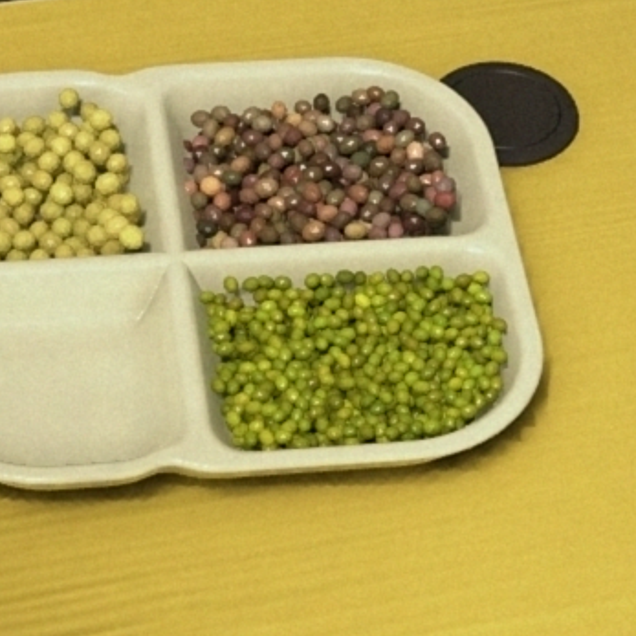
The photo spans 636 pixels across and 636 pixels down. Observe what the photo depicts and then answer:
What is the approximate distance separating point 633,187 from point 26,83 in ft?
0.58

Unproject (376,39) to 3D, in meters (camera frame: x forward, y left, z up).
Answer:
(0.907, -0.018, 0.084)

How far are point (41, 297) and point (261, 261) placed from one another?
60 millimetres

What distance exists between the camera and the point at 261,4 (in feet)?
3.00

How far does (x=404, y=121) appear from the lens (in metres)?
0.86

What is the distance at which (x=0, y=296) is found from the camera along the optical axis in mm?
804

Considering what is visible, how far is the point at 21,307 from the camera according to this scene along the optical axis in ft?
2.64

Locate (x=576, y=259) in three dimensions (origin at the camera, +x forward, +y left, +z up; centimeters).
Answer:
(84.4, -7.3, 1.7)

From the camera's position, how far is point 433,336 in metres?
0.80

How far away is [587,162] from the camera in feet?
2.86

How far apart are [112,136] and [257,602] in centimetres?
15.9

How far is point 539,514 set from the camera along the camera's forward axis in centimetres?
77.6

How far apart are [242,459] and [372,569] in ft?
0.14

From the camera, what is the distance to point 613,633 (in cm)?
75.0

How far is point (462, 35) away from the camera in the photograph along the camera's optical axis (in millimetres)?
910

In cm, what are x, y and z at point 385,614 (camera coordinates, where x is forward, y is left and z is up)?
(75.1, -1.7, -7.5)

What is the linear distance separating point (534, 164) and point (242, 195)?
89mm
